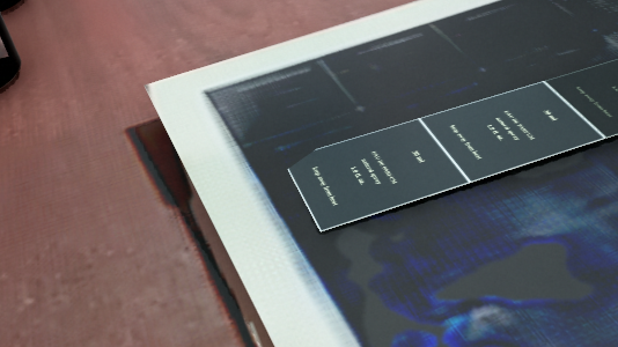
The dark printed sheet located at [551, 128] appears at a camera distance of 19 centimetres.
Out of the spot at [519, 15] and the spot at [82, 289], closest to the camera is the spot at [82, 289].
The estimated depth of the spot at [402, 333] from the camera is 15 centimetres.
Straight-line distance, the spot at [457, 72] to the dark printed sheet located at [551, 128]: 4 centimetres.
